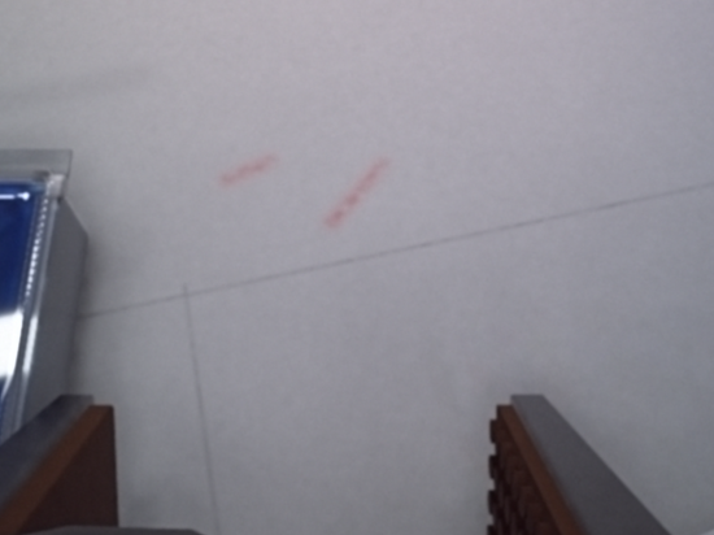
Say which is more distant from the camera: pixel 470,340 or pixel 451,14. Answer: Ranking pixel 470,340 and pixel 451,14 by depth, the farther comes out as pixel 451,14.
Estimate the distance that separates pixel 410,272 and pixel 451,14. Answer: The distance separating pixel 410,272 and pixel 451,14 is roughly 5.4 cm.
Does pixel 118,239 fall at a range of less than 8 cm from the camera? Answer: No
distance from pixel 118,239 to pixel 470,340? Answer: Taking depth into account, pixel 118,239 and pixel 470,340 are 6.0 cm apart.
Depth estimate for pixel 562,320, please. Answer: From the look of it, pixel 562,320 is 14.2 cm from the camera.
